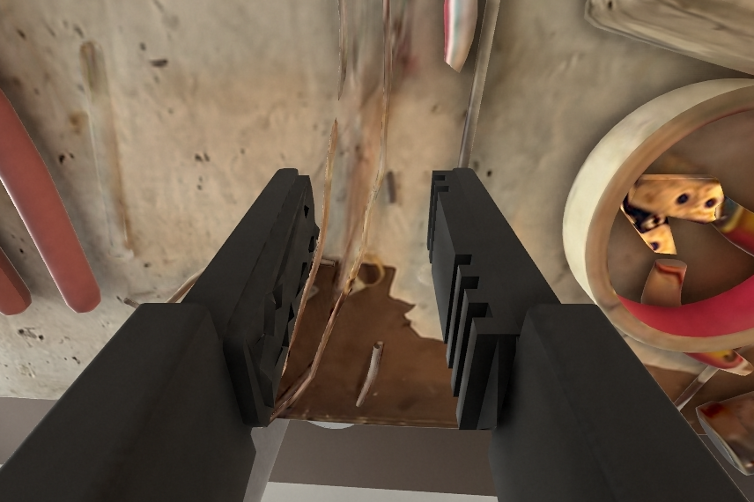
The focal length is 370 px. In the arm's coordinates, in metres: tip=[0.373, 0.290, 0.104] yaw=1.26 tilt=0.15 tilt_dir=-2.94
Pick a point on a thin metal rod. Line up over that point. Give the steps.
Thin metal rod: at (482, 64)
Where the gripper would land: (393, 130)
Offset right in the image ≈ 0.028 m
Offset up in the image ≈ 0.023 m
Image right, in the arm's axes = (cos(yaw), sin(yaw)) = (cos(1.26), sin(1.26)) = (0.306, 0.952)
Image up, in the arm's axes = (-sin(yaw), cos(yaw)) = (-0.952, 0.306)
Move = offset right × image right + offset up × image up = 0.028 × (0.306, 0.952) + 0.023 × (-0.952, 0.306) = (-0.013, 0.034) m
Goal = tip + move = (0.373, 0.290) + (-0.013, 0.034) = (0.360, 0.324) m
Distance to move = √((-0.013)² + 0.034²) = 0.036 m
Lined up already (within 0.02 m)? 0.036 ≥ 0.02, so no
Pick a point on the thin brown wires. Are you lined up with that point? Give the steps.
Thin brown wires: at (369, 209)
Where the gripper would land: (393, 130)
Offset right in the image ≈ -0.009 m
Offset up in the image ≈ -0.030 m
Image right, in the arm's axes = (cos(yaw), sin(yaw)) = (cos(1.26), sin(1.26)) = (0.306, 0.952)
Image up, in the arm's axes = (-sin(yaw), cos(yaw)) = (-0.952, 0.306)
Move = offset right × image right + offset up × image up = -0.009 × (0.306, 0.952) + (-0.030) × (-0.952, 0.306) = (0.026, -0.018) m
Goal = tip + move = (0.373, 0.290) + (0.026, -0.018) = (0.399, 0.272) m
Distance to move = √(0.026² + (-0.018)²) = 0.032 m
Lined up (within 0.02 m)? 0.032 ≥ 0.02, so no
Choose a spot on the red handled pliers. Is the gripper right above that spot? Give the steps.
Red handled pliers: at (9, 140)
Where the gripper would land: (393, 130)
Offset right in the image ≈ -0.142 m
Offset up in the image ≈ -0.003 m
Image right, in the arm's axes = (cos(yaw), sin(yaw)) = (cos(1.26), sin(1.26)) = (0.306, 0.952)
Image up, in the arm's axes = (-sin(yaw), cos(yaw)) = (-0.952, 0.306)
Move = offset right × image right + offset up × image up = -0.142 × (0.306, 0.952) + (-0.003) × (-0.952, 0.306) = (-0.041, -0.136) m
Goal = tip + move = (0.373, 0.290) + (-0.041, -0.136) = (0.332, 0.154) m
Distance to move = √((-0.041)² + (-0.136)²) = 0.142 m
Lined up (within 0.02 m)? 0.142 ≥ 0.02, so no
